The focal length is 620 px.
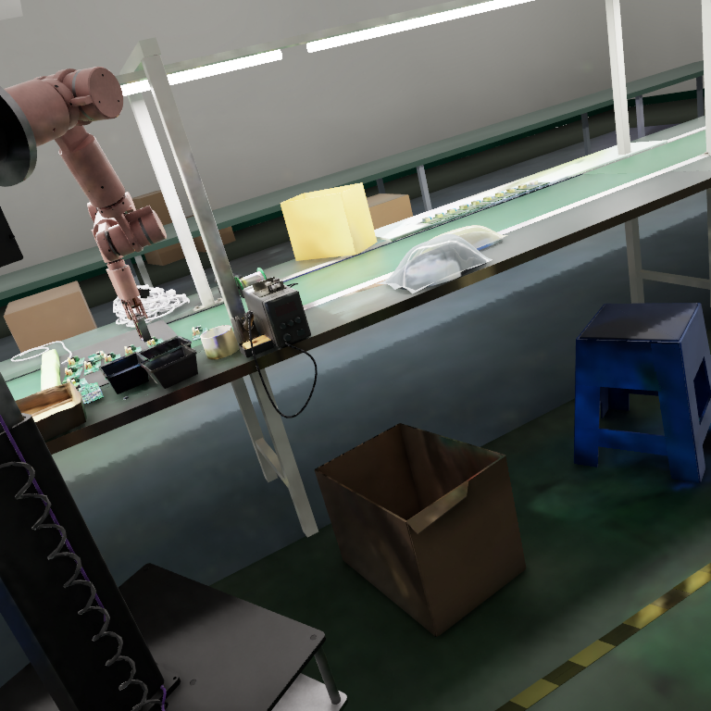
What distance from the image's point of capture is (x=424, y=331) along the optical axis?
3322mm

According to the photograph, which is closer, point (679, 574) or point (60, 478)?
point (60, 478)

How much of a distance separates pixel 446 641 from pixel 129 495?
4.972ft

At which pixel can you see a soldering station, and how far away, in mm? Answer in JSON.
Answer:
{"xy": [272, 311], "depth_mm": 1470}

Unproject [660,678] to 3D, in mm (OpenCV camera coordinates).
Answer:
(617, 652, 1255)

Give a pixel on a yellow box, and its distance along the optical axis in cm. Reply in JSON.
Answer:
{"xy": [310, 217], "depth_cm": 226.4}

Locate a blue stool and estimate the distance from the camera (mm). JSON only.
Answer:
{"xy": [603, 369], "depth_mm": 1795}

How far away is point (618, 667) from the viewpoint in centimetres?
129.9

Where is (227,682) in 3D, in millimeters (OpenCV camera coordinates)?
(-231, 588, 1117)

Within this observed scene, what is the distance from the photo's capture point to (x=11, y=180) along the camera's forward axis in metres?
0.974

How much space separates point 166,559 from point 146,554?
0.099 m

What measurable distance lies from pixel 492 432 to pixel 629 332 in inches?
25.99

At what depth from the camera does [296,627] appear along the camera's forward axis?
3.928 feet

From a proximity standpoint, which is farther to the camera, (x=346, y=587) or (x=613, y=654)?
(x=346, y=587)

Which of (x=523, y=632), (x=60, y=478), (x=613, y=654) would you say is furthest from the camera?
(x=523, y=632)

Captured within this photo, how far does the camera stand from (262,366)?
149.7 centimetres

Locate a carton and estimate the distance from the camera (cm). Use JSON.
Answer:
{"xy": [442, 510], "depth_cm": 137.1}

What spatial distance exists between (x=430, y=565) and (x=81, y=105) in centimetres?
116.1

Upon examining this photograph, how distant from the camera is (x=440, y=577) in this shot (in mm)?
1443

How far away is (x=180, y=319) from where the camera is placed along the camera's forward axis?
2022 mm

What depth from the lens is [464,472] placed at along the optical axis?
164.0 cm
